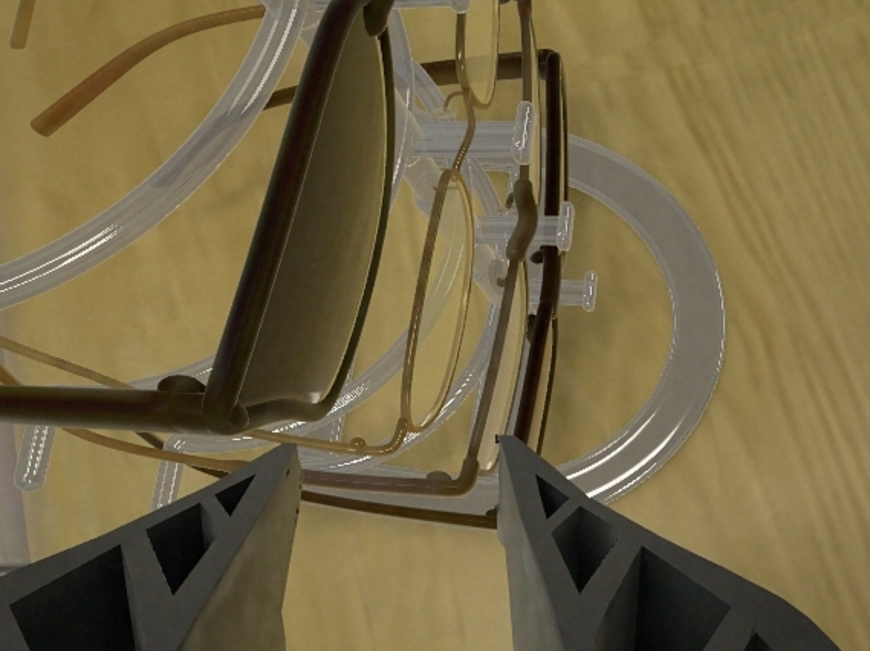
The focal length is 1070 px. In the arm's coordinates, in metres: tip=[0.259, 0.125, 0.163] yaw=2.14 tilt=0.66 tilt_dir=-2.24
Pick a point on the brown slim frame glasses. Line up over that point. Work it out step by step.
Brown slim frame glasses: at (485, 454)
Where the gripper would land: (627, 558)
Offset right in the picture: about -0.025 m
Offset up in the picture: about 0.024 m
Picture right, in the arm's axes = (cos(yaw), sin(yaw)) = (cos(2.14), sin(2.14)) = (-0.539, 0.842)
Picture up, in the arm's axes = (-sin(yaw), cos(yaw)) = (-0.842, -0.539)
Move = offset right * picture right + offset up * picture up = -0.025 * (-0.539, 0.842) + 0.024 * (-0.842, -0.539) = (-0.007, -0.034) m
Goal = tip + move = (0.259, 0.125) + (-0.007, -0.034) = (0.252, 0.091) m
Length of the move = sqrt((-0.007)^2 + (-0.034)^2) = 0.035 m
Lined up before moving (within 0.02 m)? 0.035 >= 0.02, so no
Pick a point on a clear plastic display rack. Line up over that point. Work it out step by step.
Clear plastic display rack: at (286, 29)
Where the gripper would land: (627, 558)
Offset right in the picture: about -0.029 m
Offset up in the picture: about 0.075 m
Picture right, in the arm's axes = (cos(yaw), sin(yaw)) = (cos(2.14), sin(2.14)) = (-0.539, 0.842)
Picture up, in the arm's axes = (-sin(yaw), cos(yaw)) = (-0.842, -0.539)
Move = offset right * picture right + offset up * picture up = -0.029 * (-0.539, 0.842) + 0.075 * (-0.842, -0.539) = (-0.048, -0.065) m
Goal = tip + move = (0.259, 0.125) + (-0.048, -0.065) = (0.211, 0.060) m
Length of the move = sqrt((-0.048)^2 + (-0.065)^2) = 0.081 m
Lined up before moving (within 0.02 m)? 0.081 >= 0.02, so no
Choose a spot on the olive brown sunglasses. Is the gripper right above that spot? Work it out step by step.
Olive brown sunglasses: at (329, 246)
Where the gripper would land: (627, 558)
Offset right in the picture: about -0.020 m
Offset up in the picture: about 0.039 m
Picture right, in the arm's axes = (cos(yaw), sin(yaw)) = (cos(2.14), sin(2.14)) = (-0.539, 0.842)
Picture up, in the arm's axes = (-sin(yaw), cos(yaw)) = (-0.842, -0.539)
Move = offset right * picture right + offset up * picture up = -0.020 * (-0.539, 0.842) + 0.039 * (-0.842, -0.539) = (-0.022, -0.038) m
Goal = tip + move = (0.259, 0.125) + (-0.022, -0.038) = (0.237, 0.087) m
Length of the move = sqrt((-0.022)^2 + (-0.038)^2) = 0.044 m
Lined up (within 0.02 m)? 0.044 >= 0.02, so no
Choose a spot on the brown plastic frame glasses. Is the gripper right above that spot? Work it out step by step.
Brown plastic frame glasses: at (538, 336)
Where the gripper would land: (627, 558)
Offset right in the picture: about -0.018 m
Offset up in the picture: about 0.061 m
Picture right, in the arm's axes = (cos(yaw), sin(yaw)) = (cos(2.14), sin(2.14)) = (-0.539, 0.842)
Picture up, in the arm's axes = (-sin(yaw), cos(yaw)) = (-0.842, -0.539)
Move = offset right * picture right + offset up * picture up = -0.018 * (-0.539, 0.842) + 0.061 * (-0.842, -0.539) = (-0.042, -0.048) m
Goal = tip + move = (0.259, 0.125) + (-0.042, -0.048) = (0.217, 0.077) m
Length of the move = sqrt((-0.042)^2 + (-0.048)^2) = 0.064 m
Lined up (within 0.02 m)? 0.064 >= 0.02, so no
